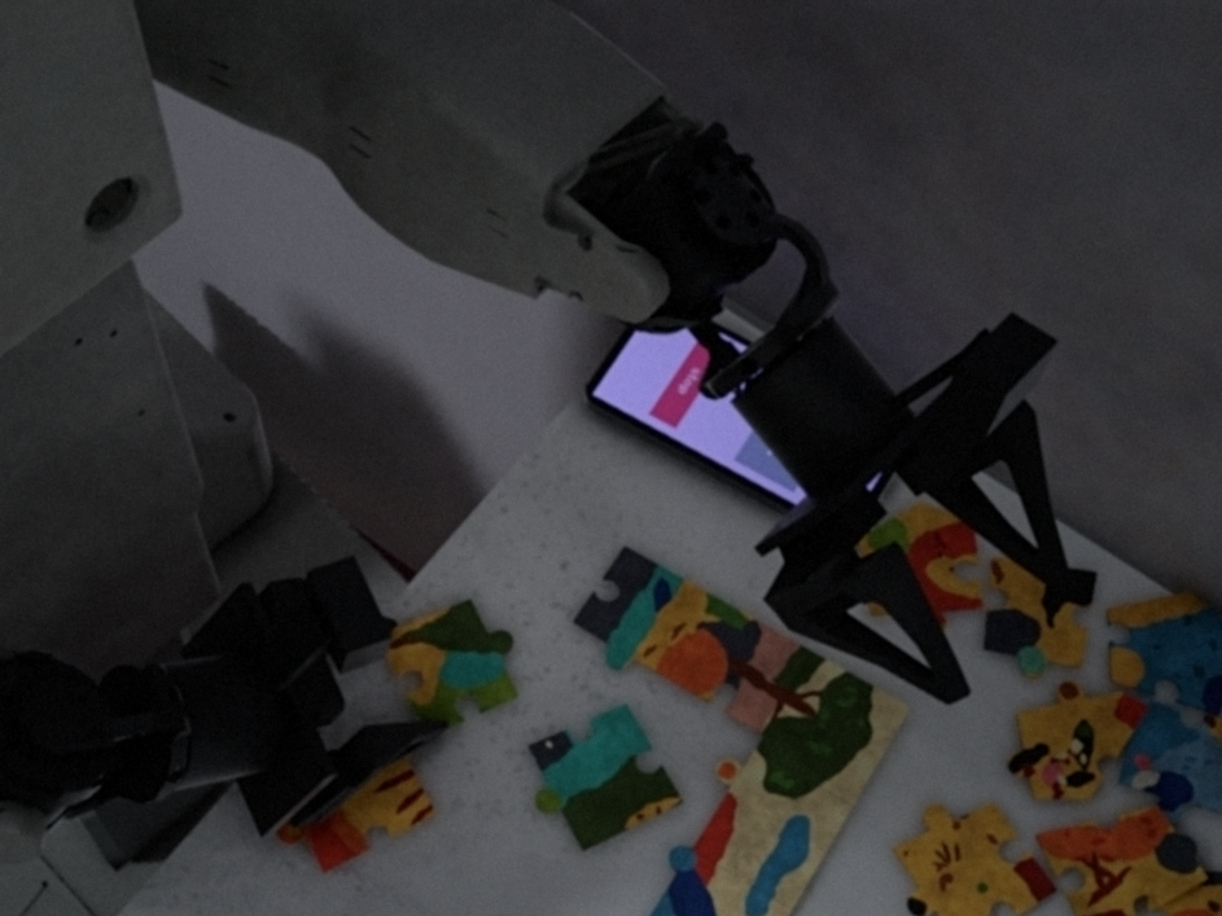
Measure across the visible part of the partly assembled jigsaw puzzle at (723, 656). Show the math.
Actual span ≈ 7.8 cm
Edges: (673, 628), (807, 704)
Span in the image = sqrt((807 - 673)^2 + (704 - 628)^2) = 154 px
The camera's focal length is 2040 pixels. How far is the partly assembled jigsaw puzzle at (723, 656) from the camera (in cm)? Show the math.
Depth = focal length * actual span / span in the image = 2040 * 7.8 / 154 = 103.3 cm
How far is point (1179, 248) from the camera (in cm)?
86.0
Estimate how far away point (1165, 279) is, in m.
0.88
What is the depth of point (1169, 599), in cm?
105.2
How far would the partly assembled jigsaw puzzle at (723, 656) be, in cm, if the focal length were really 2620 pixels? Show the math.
Depth = focal length * actual span / span in the image = 2620 * 7.8 / 154 = 132.7 cm
